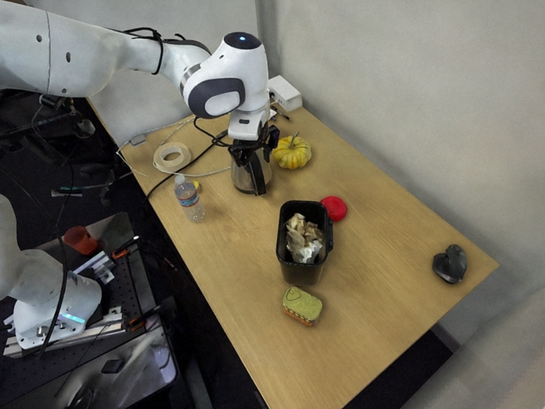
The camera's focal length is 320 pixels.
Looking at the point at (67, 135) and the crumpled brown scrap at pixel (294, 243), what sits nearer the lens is the crumpled brown scrap at pixel (294, 243).
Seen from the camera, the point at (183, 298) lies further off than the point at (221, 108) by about 1139 millimeters.
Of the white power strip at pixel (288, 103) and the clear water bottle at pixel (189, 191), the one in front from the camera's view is the clear water bottle.
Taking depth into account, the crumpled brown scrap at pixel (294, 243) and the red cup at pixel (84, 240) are 663 millimeters apart.
